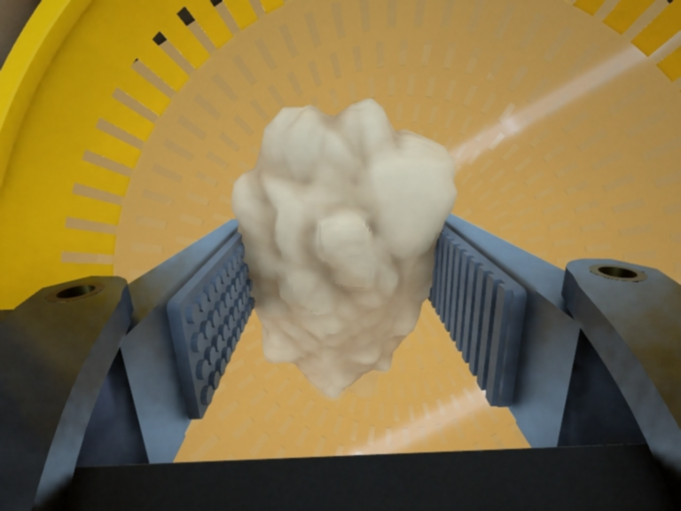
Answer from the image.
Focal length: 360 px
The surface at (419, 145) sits 0.080 metres from the camera.
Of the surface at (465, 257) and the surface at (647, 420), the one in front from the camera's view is the surface at (647, 420).
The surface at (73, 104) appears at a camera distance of 0.105 metres.
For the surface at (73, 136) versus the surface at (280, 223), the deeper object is the surface at (73, 136).
